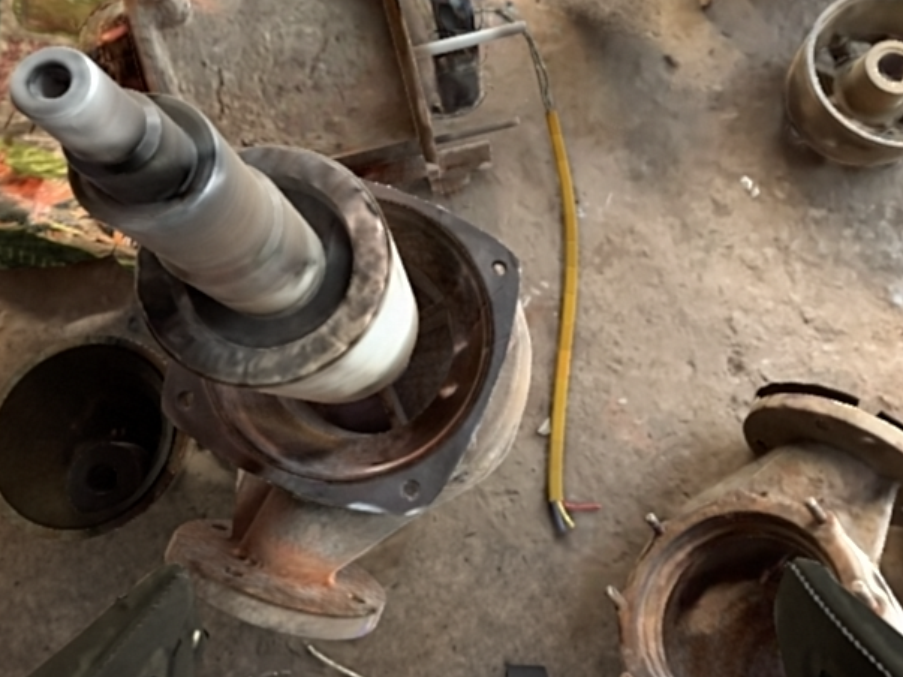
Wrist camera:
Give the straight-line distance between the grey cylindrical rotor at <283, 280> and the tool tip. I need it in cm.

15.1

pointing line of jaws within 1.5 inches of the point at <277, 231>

no

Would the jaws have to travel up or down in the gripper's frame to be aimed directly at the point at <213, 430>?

down

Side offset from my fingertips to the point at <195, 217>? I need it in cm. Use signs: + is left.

7.4

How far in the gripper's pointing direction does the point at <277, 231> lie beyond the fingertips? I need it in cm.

12.2

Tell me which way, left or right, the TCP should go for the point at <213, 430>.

left

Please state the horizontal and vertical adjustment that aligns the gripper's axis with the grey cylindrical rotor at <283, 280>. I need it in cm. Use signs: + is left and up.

[7.3, -1.2]

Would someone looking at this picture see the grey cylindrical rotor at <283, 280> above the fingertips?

yes

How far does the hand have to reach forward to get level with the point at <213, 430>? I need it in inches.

10.1

